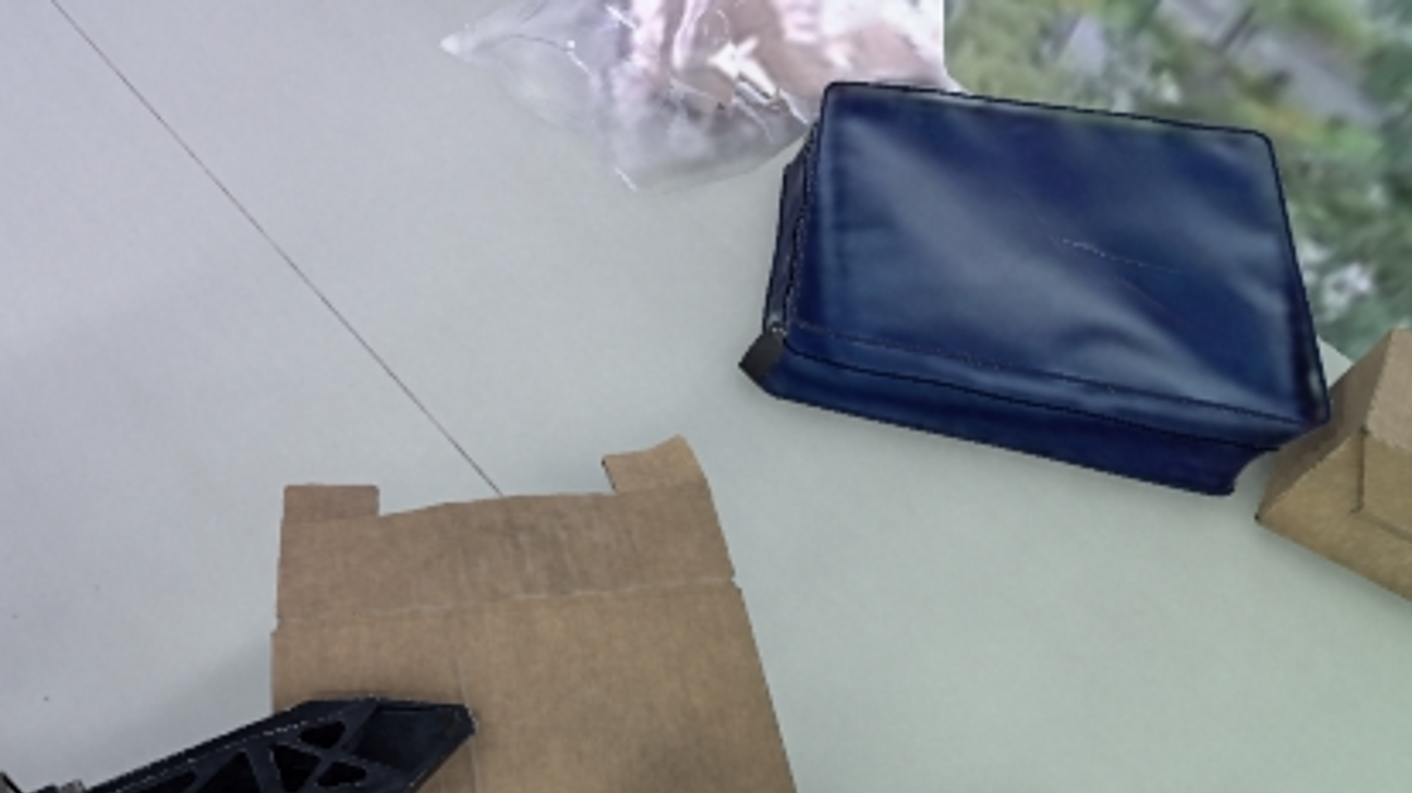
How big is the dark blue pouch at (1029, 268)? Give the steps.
True size ≈ 23.5 cm
Opposite edges: (779, 212), (1315, 332)
Size in the image = √((1315 - 779)² + (332 - 212)²) = 549 px
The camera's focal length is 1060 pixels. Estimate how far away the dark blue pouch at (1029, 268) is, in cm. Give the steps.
Distance = focal length · true size / size in the image = 1060 · 23.5 / 549 = 45.4 cm
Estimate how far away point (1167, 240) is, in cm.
47.1
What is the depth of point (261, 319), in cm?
47.4
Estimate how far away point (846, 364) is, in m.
0.456
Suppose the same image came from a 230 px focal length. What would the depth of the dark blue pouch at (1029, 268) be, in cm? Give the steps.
Distance = focal length · true size / size in the image = 230 · 23.5 / 549 = 9.8 cm
